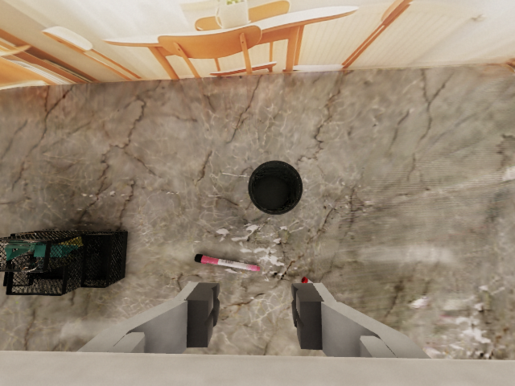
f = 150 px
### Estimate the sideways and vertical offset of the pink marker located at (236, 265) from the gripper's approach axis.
Left by 4.8 centimeters and down by 8.4 centimeters.

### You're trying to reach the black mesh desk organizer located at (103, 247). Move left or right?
Left.

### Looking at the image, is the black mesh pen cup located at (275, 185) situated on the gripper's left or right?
Right.

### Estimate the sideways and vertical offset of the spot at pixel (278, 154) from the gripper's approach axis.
Right by 4.2 centimeters and up by 15.9 centimeters.

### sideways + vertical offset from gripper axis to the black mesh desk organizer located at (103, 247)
Left by 34.5 centimeters and down by 5.0 centimeters.

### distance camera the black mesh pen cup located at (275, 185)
Around 34.7 centimeters.

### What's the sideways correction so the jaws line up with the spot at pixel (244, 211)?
Left by 3.5 centimeters.

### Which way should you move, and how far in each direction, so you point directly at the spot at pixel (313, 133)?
Right by 12.4 centimeters and up by 20.8 centimeters.

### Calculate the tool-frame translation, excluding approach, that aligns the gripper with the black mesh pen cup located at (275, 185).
Right by 3.5 centimeters and up by 8.8 centimeters.

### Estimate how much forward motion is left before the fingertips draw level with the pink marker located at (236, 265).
Around 25.0 centimeters.

